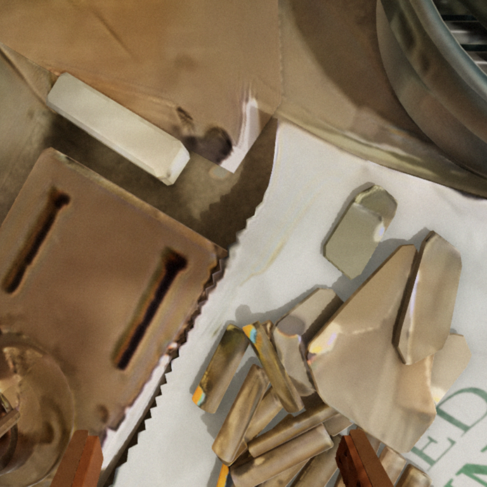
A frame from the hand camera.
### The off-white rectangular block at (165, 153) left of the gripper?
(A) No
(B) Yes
B

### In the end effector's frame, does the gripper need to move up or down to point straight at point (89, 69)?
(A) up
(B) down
A

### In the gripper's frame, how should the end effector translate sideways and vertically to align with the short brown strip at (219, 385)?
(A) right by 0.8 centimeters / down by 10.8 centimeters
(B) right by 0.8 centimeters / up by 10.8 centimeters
A

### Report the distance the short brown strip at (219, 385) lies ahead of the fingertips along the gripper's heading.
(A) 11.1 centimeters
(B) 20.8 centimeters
A

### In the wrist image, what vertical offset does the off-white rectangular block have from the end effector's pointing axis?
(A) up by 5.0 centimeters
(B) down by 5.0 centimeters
A

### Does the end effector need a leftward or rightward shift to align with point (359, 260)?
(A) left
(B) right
B

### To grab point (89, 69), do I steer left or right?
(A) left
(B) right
A

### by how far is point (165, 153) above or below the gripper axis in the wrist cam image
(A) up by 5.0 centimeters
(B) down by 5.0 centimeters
A

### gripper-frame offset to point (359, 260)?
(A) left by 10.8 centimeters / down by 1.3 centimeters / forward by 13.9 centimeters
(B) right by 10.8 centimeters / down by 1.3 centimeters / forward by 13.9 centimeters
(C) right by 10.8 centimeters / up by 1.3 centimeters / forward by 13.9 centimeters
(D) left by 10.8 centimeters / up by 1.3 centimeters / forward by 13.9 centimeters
B

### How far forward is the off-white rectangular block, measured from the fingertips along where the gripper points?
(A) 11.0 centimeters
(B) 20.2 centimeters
B

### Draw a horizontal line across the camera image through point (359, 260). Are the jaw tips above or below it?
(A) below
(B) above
A

